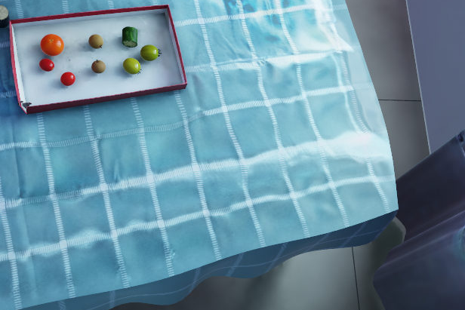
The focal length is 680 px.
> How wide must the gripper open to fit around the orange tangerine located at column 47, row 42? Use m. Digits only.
0.04
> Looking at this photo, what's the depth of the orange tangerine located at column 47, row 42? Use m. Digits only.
1.30
